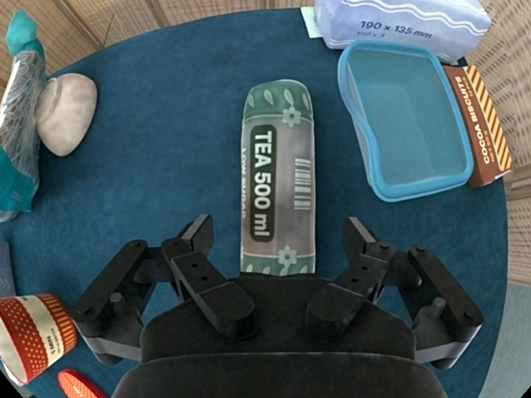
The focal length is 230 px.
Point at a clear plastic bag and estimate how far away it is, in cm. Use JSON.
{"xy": [30, 77], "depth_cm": 14.7}
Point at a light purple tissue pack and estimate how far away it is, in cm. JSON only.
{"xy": [409, 2], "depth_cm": 15.0}
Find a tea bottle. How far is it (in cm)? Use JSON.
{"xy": [272, 170], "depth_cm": 16.3}
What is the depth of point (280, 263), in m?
0.152
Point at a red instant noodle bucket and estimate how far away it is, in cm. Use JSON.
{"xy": [54, 317], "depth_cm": 15.7}
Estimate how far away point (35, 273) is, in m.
0.195
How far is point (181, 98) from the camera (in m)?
0.234
